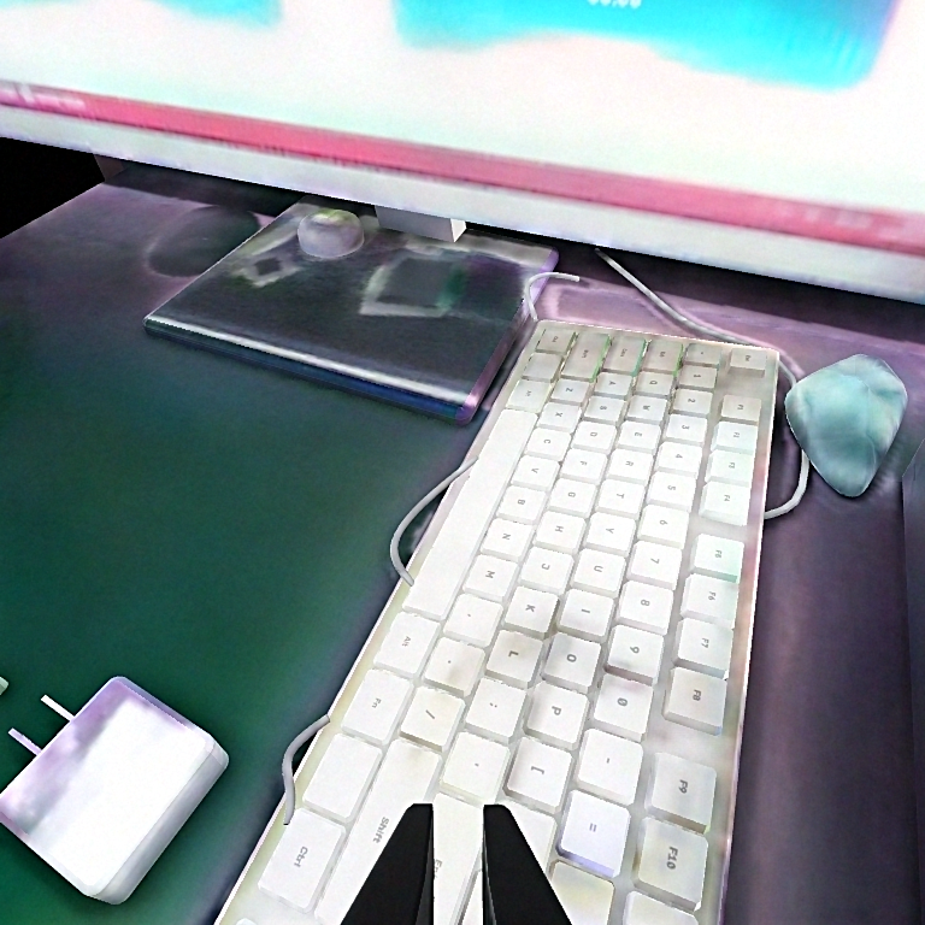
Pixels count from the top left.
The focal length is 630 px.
vertical fingertip jog to the small rounded dome in wrist frame:
up: 4.1 inches
up/down move to align with the white block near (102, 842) (tool frame):
down: 3.1 inches
the dark rectangular slab near (417, 307) along-axis distance ahead of gripper:
12.1 inches
left or right from the jaws to the dark rectangular slab near (417, 307):
left
fingertips to the pale teal crumpled cloth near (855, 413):
10.7 inches
the small rounded dome lateral displacement from the jaws:
left: 2.9 inches
the white block horizontal side vs hand:
left
